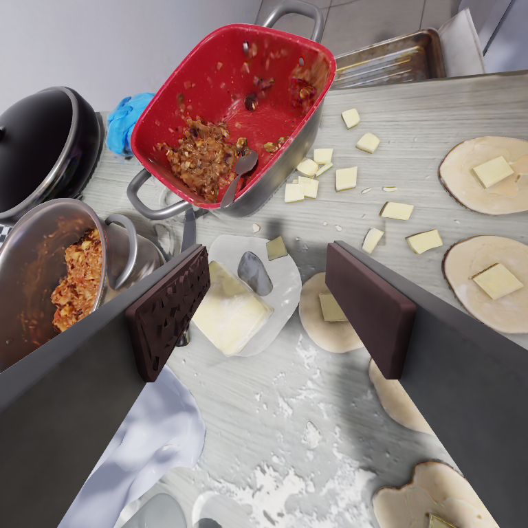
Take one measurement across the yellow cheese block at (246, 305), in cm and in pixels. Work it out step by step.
Actual span ≈ 16.7 cm
Edges: (234, 355), (263, 238)
Span in pixels = √((263 - 234)² + (355 - 238)²) = 121 px
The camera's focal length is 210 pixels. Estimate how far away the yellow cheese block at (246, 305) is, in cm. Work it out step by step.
Depth = focal length × actual span / span in pixels = 210 × 16.7 / 121 = 29.0 cm
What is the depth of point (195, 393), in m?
0.307
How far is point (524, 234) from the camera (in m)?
0.234
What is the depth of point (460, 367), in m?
0.033
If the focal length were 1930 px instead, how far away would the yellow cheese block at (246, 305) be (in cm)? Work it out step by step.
Depth = focal length × actual span / span in pixels = 1930 × 16.7 / 121 = 266.4 cm
